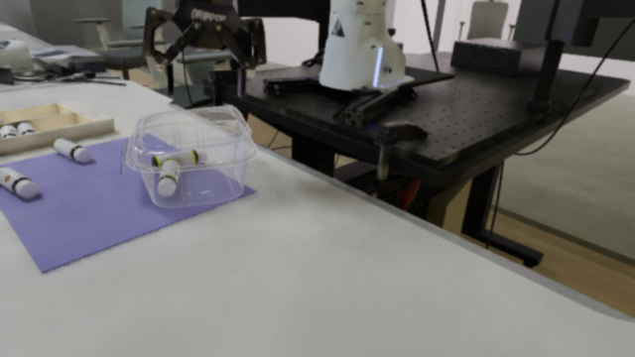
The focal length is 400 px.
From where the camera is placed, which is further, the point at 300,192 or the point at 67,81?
the point at 67,81

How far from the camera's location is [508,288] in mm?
392

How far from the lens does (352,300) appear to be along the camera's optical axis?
0.367 m

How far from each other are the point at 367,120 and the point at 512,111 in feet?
1.117

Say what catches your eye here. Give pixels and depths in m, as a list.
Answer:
- black box [518,63]: 1.150 m
- clear box [227,124]: 0.529 m
- single bottle [67,150]: 0.618 m

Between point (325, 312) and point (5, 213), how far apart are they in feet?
1.334

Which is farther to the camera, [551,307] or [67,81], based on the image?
[67,81]

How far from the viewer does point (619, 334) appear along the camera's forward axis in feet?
1.122

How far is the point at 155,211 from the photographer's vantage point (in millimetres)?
495

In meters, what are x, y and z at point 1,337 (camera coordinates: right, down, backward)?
(-0.248, 0.125, -0.314)

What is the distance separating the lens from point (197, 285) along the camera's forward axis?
0.378 m

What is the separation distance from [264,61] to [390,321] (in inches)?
14.31

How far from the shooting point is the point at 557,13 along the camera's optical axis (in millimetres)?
738

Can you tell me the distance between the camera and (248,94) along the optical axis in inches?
33.50

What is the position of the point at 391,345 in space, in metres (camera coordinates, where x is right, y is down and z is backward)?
(0.059, 0.134, -0.322)

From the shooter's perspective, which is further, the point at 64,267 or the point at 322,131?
the point at 322,131

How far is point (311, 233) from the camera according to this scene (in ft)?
1.532

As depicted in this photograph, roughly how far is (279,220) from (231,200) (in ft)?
0.260
